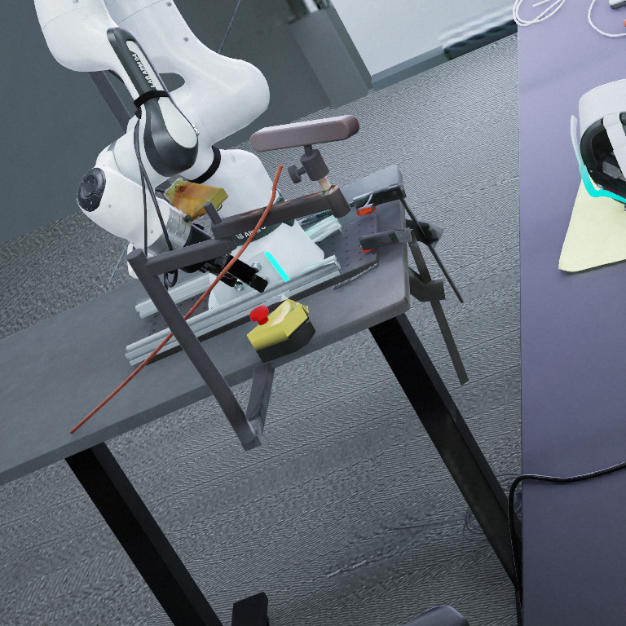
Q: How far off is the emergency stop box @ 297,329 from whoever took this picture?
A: The depth is 12.8 feet.
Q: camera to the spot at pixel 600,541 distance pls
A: It's about 10.8 feet away.
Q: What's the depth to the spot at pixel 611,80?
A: It's 14.7 feet away.
